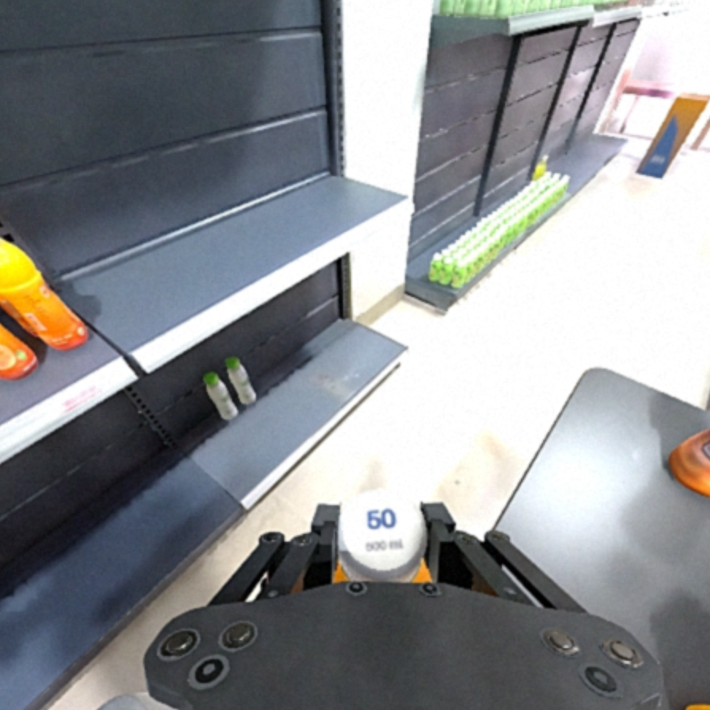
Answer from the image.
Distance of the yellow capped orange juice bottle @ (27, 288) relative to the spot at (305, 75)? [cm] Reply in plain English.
Roughly 88 cm in a straight line.
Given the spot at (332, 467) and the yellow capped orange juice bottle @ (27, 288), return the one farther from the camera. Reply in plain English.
The more distant is the spot at (332, 467).
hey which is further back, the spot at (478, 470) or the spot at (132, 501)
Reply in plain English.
I'd go with the spot at (478, 470).
